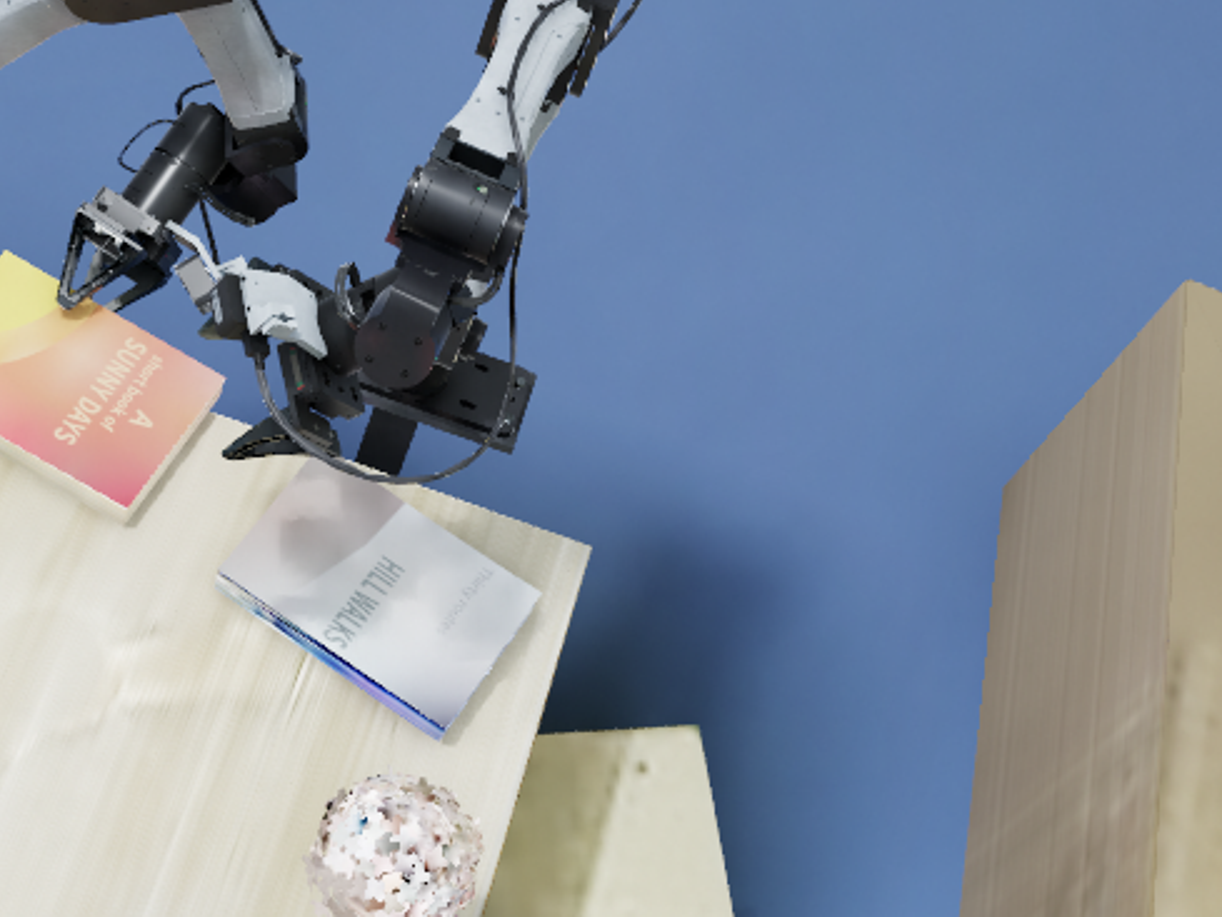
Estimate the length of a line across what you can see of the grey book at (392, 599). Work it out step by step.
Actual size ≈ 22.4 cm
Edge pixels: (265, 512), (492, 668)
Size in the image = sqrt((492 - 265)^2 + (668 - 512)^2) = 275 px
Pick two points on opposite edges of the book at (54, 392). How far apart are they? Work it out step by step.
Actual size ≈ 15.3 cm
Edge pixels: (14, 462), (104, 307)
Size in the image = sqrt((104 - 14)^2 + (462 - 307)^2) = 179 px
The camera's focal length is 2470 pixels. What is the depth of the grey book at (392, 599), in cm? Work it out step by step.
Depth = focal length * actual size / size in the image = 2470 * 22.4 / 275 = 201.2 cm
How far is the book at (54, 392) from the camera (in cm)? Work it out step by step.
Depth = focal length * actual size / size in the image = 2470 * 15.3 / 179 = 211.1 cm
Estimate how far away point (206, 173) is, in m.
2.112
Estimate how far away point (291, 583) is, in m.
1.985
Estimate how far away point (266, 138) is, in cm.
208.1
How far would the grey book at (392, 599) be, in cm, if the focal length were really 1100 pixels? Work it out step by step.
Depth = focal length * actual size / size in the image = 1100 * 22.4 / 275 = 89.6 cm
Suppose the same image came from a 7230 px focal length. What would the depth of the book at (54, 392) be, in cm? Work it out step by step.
Depth = focal length * actual size / size in the image = 7230 * 15.3 / 179 = 618.0 cm
